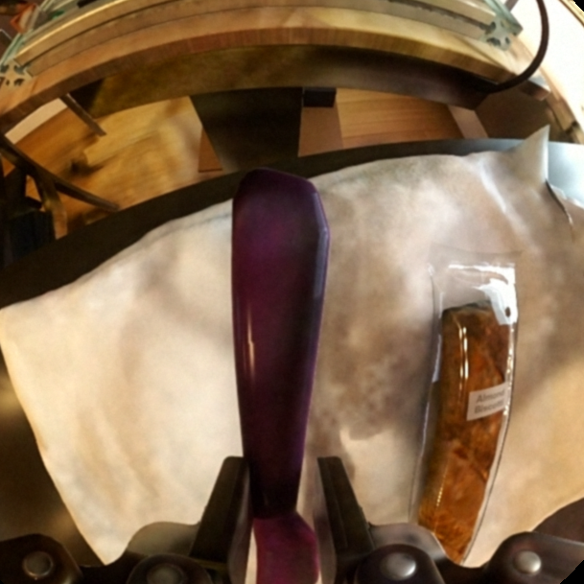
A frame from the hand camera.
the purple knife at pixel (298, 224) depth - 6 centimetres
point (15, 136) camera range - 83 centimetres
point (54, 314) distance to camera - 10 centimetres
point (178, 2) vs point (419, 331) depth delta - 3 centimetres
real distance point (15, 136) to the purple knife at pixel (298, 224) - 190 centimetres
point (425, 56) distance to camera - 15 centimetres
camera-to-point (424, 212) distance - 10 centimetres
